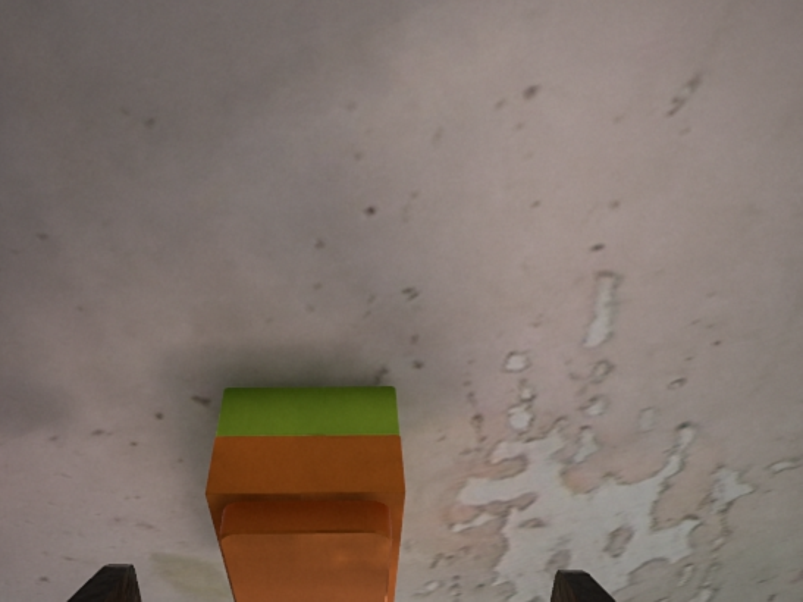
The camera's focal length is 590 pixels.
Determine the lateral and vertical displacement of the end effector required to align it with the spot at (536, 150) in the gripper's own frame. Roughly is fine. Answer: 1 inch to the right; 3 inches up.
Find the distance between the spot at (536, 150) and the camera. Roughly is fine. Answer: 3 inches.
